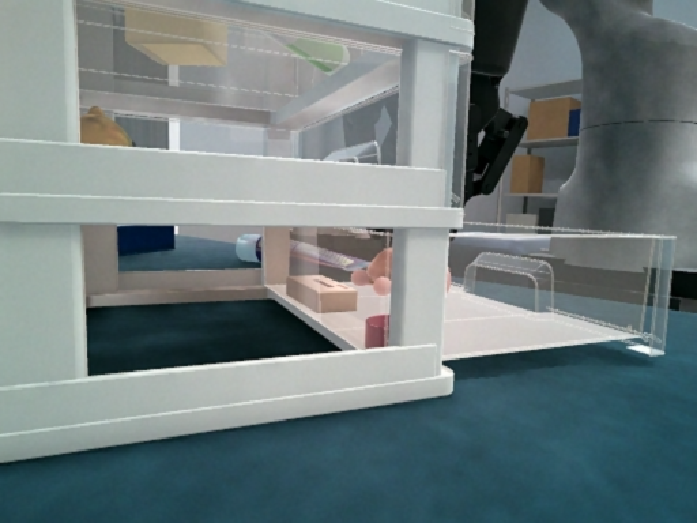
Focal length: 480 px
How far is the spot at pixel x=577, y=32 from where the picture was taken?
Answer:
~50 cm.
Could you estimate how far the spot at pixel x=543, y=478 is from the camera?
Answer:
~12 cm.
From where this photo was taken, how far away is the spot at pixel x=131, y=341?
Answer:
~23 cm.
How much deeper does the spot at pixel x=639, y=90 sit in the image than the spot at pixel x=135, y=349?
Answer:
~22 cm.
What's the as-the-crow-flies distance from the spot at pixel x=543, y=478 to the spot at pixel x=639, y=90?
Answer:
~44 cm.
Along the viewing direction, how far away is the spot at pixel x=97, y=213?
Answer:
~12 cm.
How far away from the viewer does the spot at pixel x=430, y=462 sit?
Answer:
~13 cm.
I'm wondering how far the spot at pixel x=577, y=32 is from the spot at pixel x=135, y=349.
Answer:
~52 cm.
